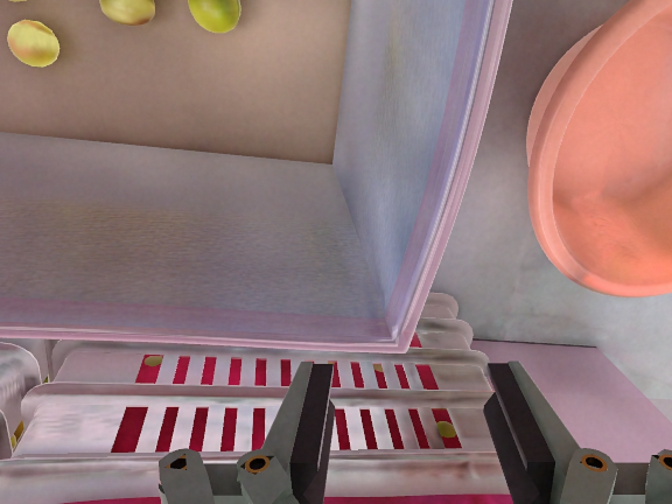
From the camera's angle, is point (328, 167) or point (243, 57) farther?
point (328, 167)

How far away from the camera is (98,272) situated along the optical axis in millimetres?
257

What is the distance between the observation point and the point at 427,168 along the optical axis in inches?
8.80

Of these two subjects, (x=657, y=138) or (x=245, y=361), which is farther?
(x=657, y=138)

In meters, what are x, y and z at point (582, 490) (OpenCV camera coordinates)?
(0.057, 0.055, 0.107)

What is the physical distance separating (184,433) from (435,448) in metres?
0.179

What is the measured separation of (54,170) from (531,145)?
15.28 inches

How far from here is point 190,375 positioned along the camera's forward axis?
38.6 cm

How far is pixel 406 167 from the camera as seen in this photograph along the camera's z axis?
9.90 inches

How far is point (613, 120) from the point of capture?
0.461m

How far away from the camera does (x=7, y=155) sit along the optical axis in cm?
37.2

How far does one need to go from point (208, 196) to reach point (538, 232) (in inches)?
10.41

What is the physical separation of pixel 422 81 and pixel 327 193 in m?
0.172

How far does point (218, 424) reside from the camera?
1.142ft

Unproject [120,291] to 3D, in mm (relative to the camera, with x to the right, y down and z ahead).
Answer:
(-104, 19, 246)

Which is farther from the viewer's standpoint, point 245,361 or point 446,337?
point 446,337

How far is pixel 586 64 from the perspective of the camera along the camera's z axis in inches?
12.79
